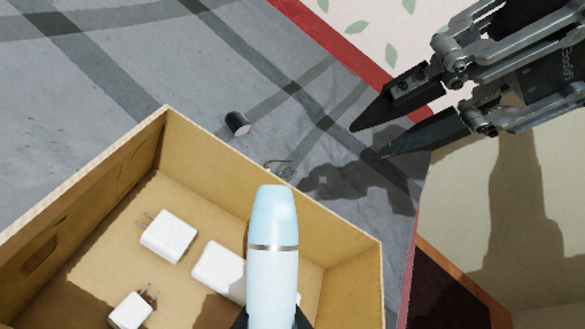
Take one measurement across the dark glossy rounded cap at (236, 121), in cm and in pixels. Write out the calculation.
True size ≈ 4.6 cm
Endpoints: (229, 112), (245, 133)
Size in the image = √((245 − 229)² + (133 − 112)²) = 26 px
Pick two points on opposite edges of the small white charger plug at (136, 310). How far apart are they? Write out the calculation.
True size ≈ 2.8 cm
Endpoints: (124, 298), (145, 319)
Size in the image = √((145 − 124)² + (319 − 298)²) = 30 px
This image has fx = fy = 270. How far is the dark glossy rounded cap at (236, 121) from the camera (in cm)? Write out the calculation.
Distance from the camera = focal length × true size ÷ size in the image = 270 × 4.6 ÷ 26 = 47.8 cm
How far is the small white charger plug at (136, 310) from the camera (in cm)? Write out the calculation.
Distance from the camera = focal length × true size ÷ size in the image = 270 × 2.8 ÷ 30 = 25.2 cm
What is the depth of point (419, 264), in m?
1.16
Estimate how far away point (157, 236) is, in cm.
29.6
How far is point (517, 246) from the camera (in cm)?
109.9
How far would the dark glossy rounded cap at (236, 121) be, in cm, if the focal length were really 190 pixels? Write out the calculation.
Distance from the camera = focal length × true size ÷ size in the image = 190 × 4.6 ÷ 26 = 33.6 cm
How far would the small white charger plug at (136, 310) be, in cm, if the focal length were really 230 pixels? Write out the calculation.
Distance from the camera = focal length × true size ÷ size in the image = 230 × 2.8 ÷ 30 = 21.5 cm
